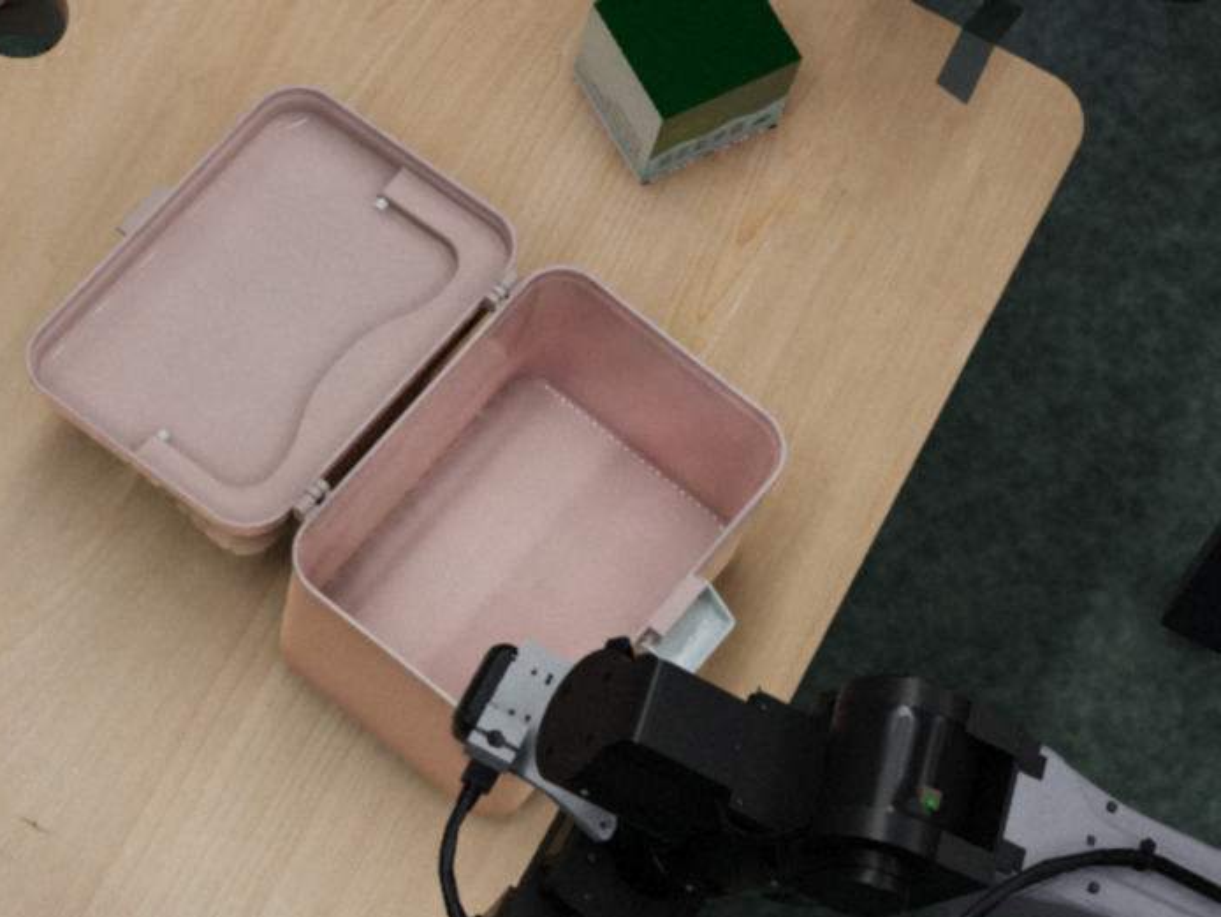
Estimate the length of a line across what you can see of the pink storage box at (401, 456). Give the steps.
True size ≈ 21.1 cm
Edges: (286, 600), (556, 264)
Apparent size = sqrt((556 - 286)^2 + (600 - 264)^2) = 431 px
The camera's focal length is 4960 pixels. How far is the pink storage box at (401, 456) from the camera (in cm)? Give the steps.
Distance from the camera = focal length * true size / apparent size = 4960 * 21.1 / 431 = 242.8 cm
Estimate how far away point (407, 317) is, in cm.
239.5
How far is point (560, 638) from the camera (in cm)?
245.2
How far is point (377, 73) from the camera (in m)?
2.560
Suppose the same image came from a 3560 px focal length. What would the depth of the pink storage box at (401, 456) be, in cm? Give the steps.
Distance from the camera = focal length * true size / apparent size = 3560 * 21.1 / 431 = 174.3 cm
